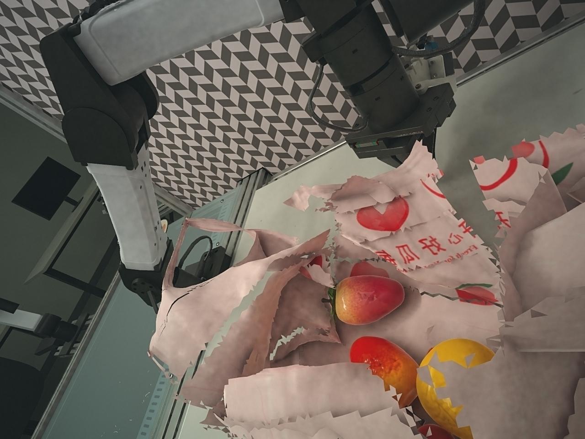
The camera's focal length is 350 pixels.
Between the red fake fruit at x=353, y=294 and the pink bag at x=529, y=381, the one closer to the camera is the pink bag.
The distance between the lens and the surface at x=457, y=156 is 0.41 m.
The image puts the surface at x=356, y=131 at a depth of 0.33 m.
The surface at x=580, y=250 appears at a camera distance of 0.15 m.
The depth of the surface at x=529, y=195 is 0.25 m.
From the red fake fruit at x=353, y=294 to the surface at x=457, y=156 it is 0.21 m.
Of the surface at x=177, y=281 and the surface at x=75, y=335, the more distant from the viewpoint is the surface at x=75, y=335.
